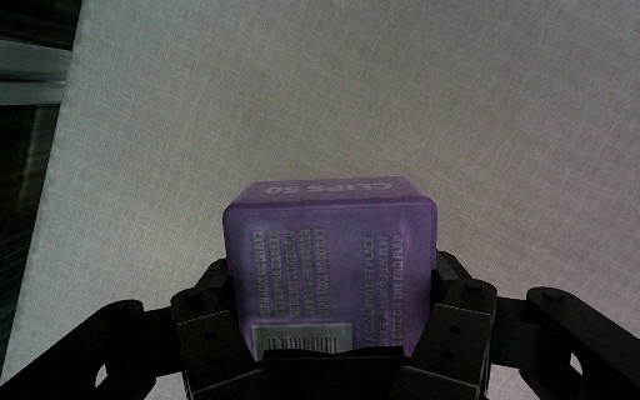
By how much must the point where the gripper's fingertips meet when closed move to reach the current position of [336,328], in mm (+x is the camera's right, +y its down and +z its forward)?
(1, 16, -26)

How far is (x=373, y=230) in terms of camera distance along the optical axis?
11.7 cm

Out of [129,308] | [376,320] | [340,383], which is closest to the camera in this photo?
[340,383]

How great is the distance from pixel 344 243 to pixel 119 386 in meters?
0.073

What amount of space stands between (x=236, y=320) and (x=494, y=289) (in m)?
0.079

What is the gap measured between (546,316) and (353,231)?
2.14 inches

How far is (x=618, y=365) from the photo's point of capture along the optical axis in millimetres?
74

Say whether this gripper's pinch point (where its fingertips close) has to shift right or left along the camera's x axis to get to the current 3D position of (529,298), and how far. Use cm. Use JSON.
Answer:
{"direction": "right", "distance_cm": 5.0}

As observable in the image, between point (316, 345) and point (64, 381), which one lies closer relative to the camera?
point (64, 381)

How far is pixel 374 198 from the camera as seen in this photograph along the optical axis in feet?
0.383

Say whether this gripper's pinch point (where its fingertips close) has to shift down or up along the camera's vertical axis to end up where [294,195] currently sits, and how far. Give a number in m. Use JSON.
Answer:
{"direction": "up", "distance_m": 0.028}

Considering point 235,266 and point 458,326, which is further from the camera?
point 235,266

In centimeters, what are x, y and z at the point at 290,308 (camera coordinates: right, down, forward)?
(-1.0, 3.5, 12.5)

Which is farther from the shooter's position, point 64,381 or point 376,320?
point 376,320

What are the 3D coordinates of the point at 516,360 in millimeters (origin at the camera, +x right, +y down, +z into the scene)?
(52, 42, 101)

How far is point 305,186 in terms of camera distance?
13.6 cm

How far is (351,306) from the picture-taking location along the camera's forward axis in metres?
0.124

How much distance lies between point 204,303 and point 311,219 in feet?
0.127

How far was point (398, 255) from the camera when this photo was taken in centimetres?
11.9

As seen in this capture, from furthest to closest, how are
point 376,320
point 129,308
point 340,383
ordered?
point 376,320 > point 129,308 > point 340,383

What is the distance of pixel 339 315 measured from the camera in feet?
0.410

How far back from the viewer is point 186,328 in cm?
8.4

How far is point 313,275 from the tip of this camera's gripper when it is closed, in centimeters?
3.1

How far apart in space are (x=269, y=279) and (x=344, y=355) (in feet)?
0.148

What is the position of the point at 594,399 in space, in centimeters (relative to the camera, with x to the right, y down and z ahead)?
(5.7, 4.1, 7.9)

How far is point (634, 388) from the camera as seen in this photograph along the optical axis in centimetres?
6.9

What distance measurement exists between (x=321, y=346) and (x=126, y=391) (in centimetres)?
5.8
